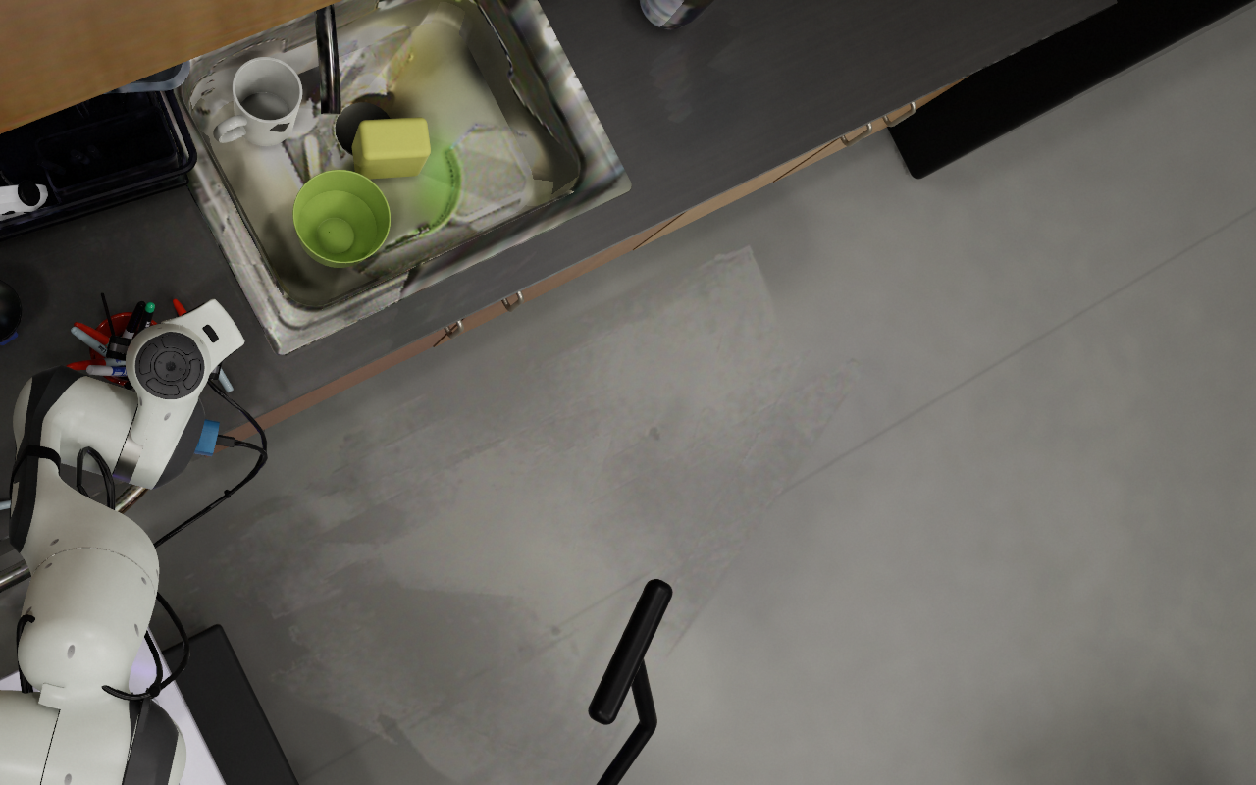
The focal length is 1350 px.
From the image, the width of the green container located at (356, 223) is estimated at 14 centimeters.
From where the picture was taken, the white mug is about 203 centimeters away.
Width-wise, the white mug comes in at 9 centimeters.
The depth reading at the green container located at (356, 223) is 203 centimeters.
